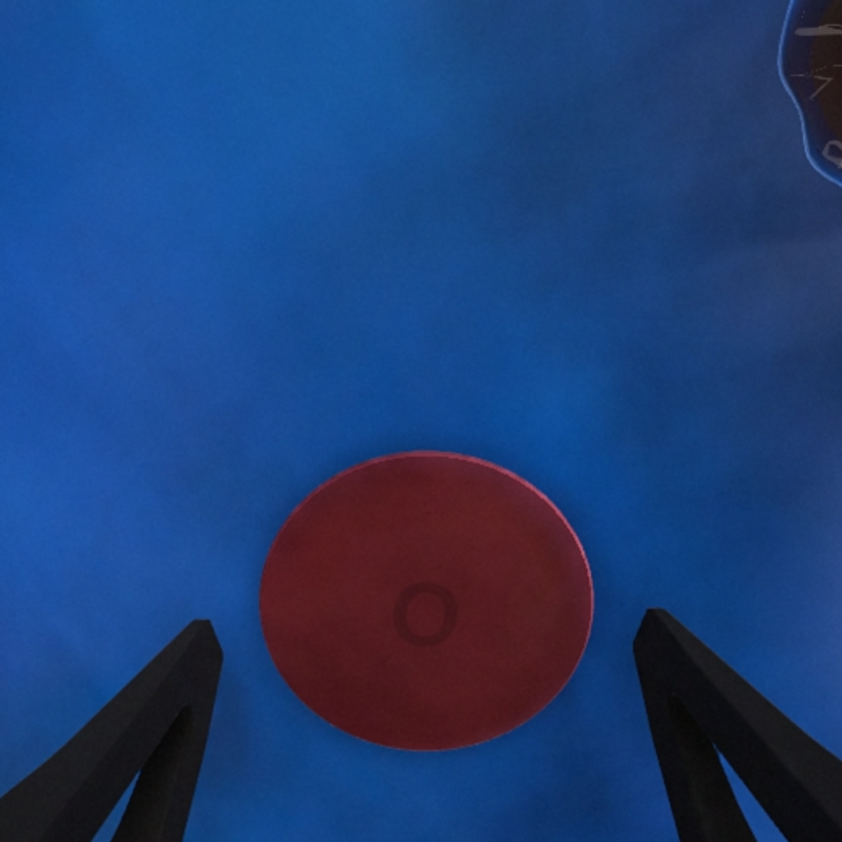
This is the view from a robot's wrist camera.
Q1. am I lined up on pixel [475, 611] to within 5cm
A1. Yes.

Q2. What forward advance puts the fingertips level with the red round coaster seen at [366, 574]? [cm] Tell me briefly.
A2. About 2.3cm, forward only.

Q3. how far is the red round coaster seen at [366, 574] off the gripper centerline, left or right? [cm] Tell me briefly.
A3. 1.5cm left, approximately.

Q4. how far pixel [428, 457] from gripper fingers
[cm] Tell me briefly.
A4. 4.0cm away.

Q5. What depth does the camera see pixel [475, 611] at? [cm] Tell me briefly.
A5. 13.2cm from the camera.

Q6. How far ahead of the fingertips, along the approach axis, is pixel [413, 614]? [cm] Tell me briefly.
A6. 1.9cm in the pointing direction.

